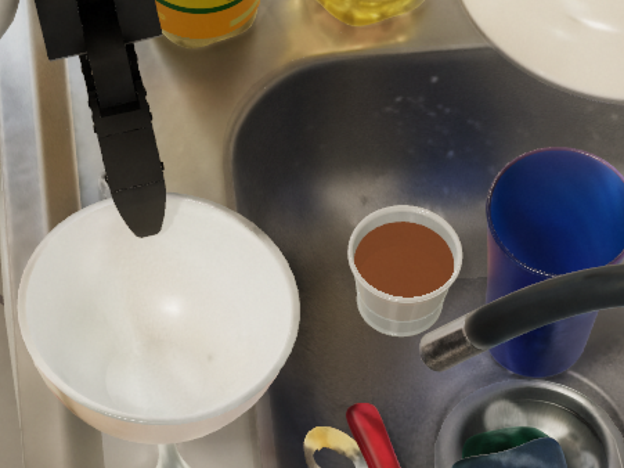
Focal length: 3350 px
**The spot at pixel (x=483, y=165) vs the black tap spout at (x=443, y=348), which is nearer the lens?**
Checking the spot at pixel (x=483, y=165) against the black tap spout at (x=443, y=348), the one with less depth is the black tap spout at (x=443, y=348).

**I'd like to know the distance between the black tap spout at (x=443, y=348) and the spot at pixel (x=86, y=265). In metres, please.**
The spot at pixel (x=86, y=265) lies at a distance from the black tap spout at (x=443, y=348) of about 0.18 m.

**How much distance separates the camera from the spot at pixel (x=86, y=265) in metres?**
The spot at pixel (x=86, y=265) is at a depth of 1.65 m.

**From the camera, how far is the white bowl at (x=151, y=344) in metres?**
From the lens, the white bowl at (x=151, y=344) is about 1.67 m away.

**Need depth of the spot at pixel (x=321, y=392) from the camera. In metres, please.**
Relative to the camera, the spot at pixel (x=321, y=392) sits at a depth of 1.90 m.

